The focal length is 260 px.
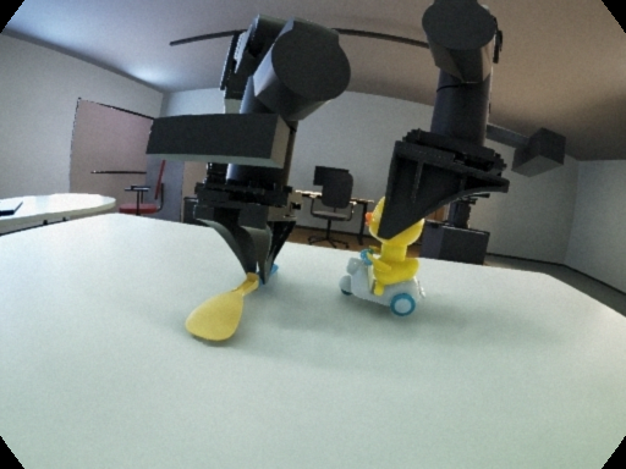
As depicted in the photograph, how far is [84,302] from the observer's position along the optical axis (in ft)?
0.54

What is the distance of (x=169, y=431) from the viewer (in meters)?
0.09

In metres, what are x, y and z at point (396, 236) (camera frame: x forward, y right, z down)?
(0.224, 0.076, 0.002)

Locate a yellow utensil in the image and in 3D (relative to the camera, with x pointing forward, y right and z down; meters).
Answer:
(220, 324), at (0.172, -0.068, 0.066)

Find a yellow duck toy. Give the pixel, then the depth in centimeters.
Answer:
[404,293], 23.0 centimeters

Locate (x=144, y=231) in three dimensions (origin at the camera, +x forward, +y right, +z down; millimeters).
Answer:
(436, -336, -6)

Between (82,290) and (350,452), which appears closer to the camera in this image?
(350,452)

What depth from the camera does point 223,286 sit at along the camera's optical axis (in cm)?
26.5

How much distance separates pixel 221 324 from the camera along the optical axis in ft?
0.56

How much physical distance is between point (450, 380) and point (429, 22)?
263 mm

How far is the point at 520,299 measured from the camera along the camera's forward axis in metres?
0.30

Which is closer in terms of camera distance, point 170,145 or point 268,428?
point 268,428

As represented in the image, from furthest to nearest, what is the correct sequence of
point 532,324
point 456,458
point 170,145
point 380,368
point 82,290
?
point 532,324 → point 82,290 → point 380,368 → point 170,145 → point 456,458

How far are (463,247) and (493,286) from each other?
0.23 meters

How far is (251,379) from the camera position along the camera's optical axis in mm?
138

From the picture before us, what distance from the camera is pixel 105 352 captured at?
0.396ft

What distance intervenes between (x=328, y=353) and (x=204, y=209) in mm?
143

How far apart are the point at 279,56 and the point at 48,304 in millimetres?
281

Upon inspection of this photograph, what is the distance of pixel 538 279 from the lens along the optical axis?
1.376 ft
